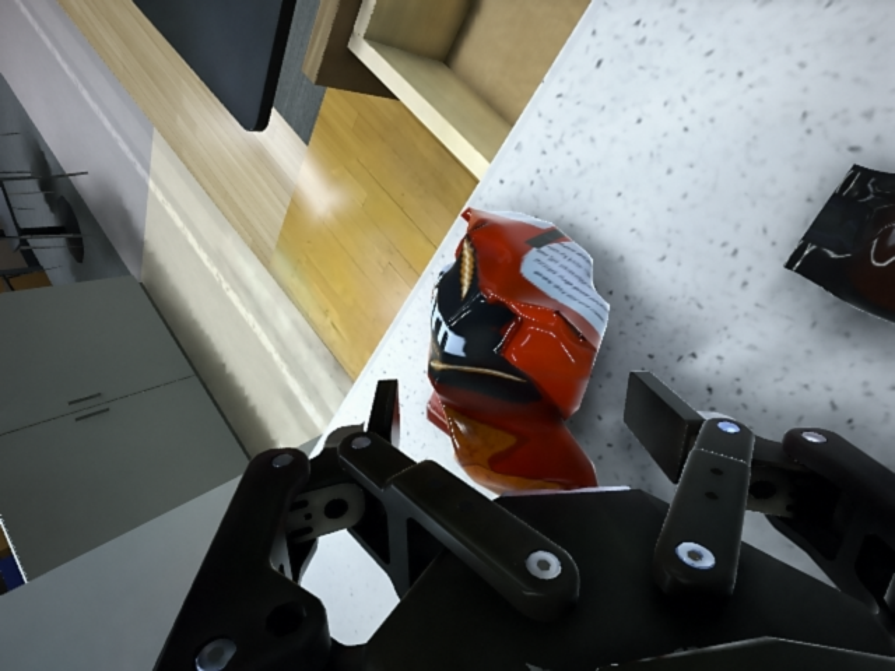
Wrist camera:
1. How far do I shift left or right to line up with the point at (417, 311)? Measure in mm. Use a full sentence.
The left-right offset of the point at (417, 311) with respect to the end effector is 36 millimeters to the left.
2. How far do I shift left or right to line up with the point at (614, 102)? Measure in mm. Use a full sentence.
The left-right offset of the point at (614, 102) with respect to the end effector is 41 millimeters to the right.
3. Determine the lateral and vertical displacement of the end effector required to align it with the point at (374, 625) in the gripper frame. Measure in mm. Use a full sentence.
The sideways and vertical offset from the gripper's axis to the point at (374, 625) is 80 millimeters to the left and 291 millimeters down.
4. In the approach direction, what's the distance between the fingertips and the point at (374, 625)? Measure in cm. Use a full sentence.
The approach depth from the fingertips to the point at (374, 625) is about 13.1 centimeters.
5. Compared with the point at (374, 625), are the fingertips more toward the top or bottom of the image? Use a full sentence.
The fingertips are closer to the top edge than the point at (374, 625).
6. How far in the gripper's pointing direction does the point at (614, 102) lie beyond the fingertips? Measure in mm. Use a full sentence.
Counting only the direction the gripper points, the point at (614, 102) is ahead of the jaw tips by 28 millimeters.
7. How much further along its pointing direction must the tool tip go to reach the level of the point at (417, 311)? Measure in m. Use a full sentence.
Only counting the approach direction, the point at (417, 311) is forward of the fingertip plane by 0.095 meters.
